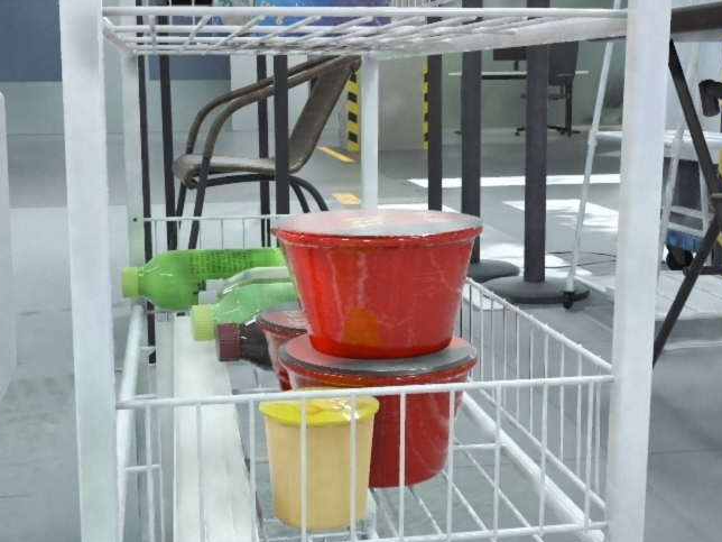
Operator: From where the camera is, is the white wire rack seen at (640, 233) the more distant one compared to the red lidded cup noodles seen at (368, 299)? (Y/N)
Robot: N
Operator: Checking: how far is the surface at (344, 371) from my camera right now?
Robot: 61.0 centimeters
Operator: Which sits further from the lens, the surface at (636, 361) or the surface at (11, 402)?
Robot: The surface at (11, 402)
Operator: Pick the nearer of the surface at (627, 312) and the surface at (331, 342).
Robot: The surface at (627, 312)
Operator: Roughly how far is the white wire rack seen at (640, 233) from the red lidded cup noodles seen at (368, 299) in the actual scene?
Robot: 16.6 centimeters
Operator: Looking at this photo, what's the depth of the surface at (419, 255)?
Robot: 60.2 centimeters
